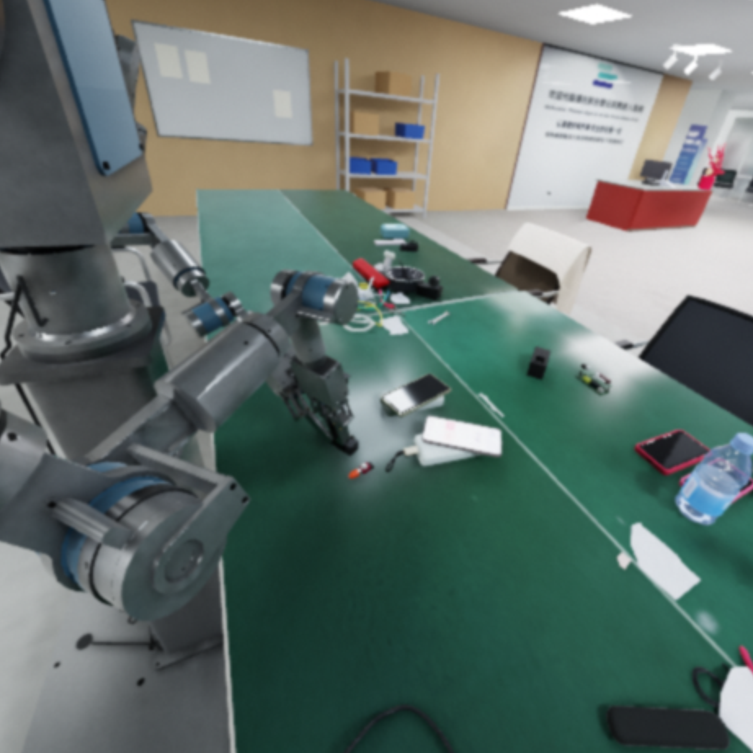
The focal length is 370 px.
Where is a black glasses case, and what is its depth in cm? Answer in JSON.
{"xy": [634, 724], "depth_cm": 43.8}
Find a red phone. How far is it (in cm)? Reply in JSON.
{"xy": [678, 453], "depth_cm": 83.7}
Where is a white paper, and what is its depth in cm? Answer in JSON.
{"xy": [739, 696], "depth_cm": 47.4}
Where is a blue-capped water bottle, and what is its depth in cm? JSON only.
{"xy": [721, 466], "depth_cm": 64.1}
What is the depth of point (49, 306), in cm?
41.8
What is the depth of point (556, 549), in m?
0.632
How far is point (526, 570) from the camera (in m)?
0.597
